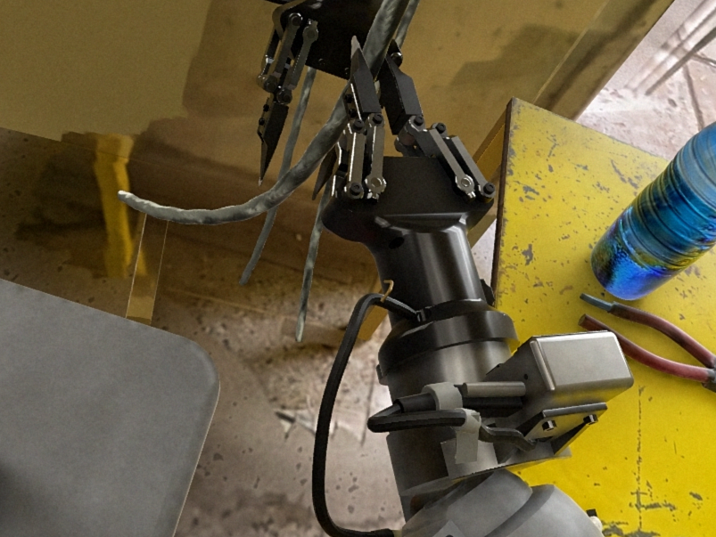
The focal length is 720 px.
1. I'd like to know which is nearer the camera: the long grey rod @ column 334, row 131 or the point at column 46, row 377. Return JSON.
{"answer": "long grey rod @ column 334, row 131"}
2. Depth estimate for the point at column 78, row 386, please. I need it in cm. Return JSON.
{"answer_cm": 75.6}
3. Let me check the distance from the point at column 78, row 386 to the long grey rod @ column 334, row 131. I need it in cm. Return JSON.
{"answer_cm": 45.3}
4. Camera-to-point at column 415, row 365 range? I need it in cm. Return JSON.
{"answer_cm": 32.7}
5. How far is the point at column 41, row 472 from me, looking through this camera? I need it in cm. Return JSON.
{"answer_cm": 70.2}
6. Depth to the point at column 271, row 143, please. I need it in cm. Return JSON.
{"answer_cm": 50.2}
